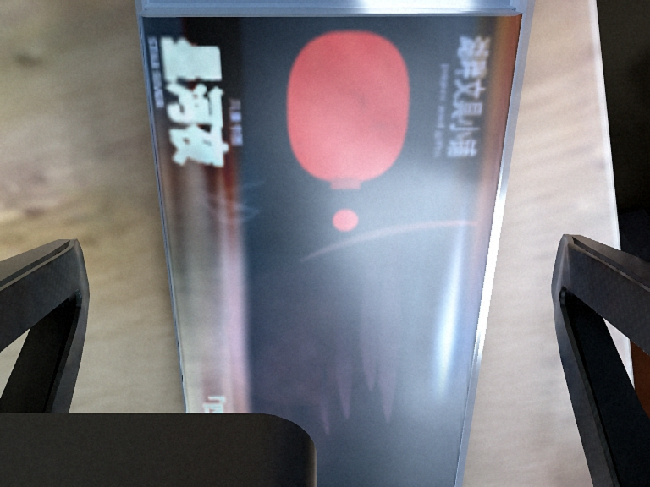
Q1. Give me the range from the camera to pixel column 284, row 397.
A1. 7.9 in

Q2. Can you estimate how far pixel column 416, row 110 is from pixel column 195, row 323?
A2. 2.9 in

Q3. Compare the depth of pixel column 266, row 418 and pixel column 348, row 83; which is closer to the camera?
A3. pixel column 266, row 418

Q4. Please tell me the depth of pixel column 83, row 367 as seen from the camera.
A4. 9.3 in

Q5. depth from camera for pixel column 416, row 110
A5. 6.3 in

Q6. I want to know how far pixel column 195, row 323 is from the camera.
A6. 7.4 in

